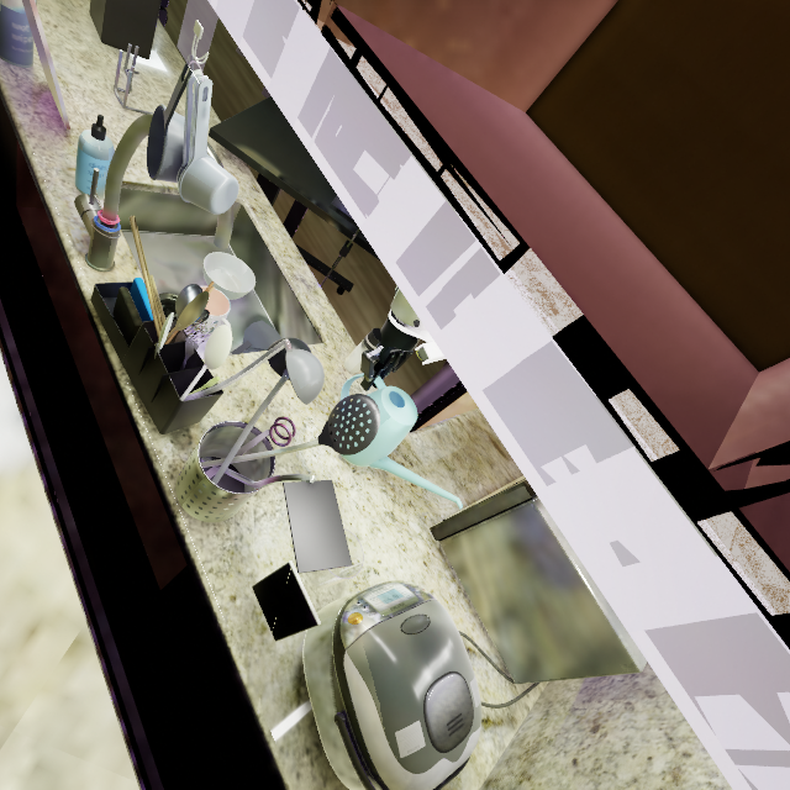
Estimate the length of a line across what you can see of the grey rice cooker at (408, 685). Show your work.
Actual size ~ 22.9 cm
Edges: (313, 711), (472, 669)
Size in pixels = sqrt((472 - 313)**2 + (711 - 669)**2) = 164 px
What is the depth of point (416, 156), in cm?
25.8
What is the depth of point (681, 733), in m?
0.617
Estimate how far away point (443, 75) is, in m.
0.341
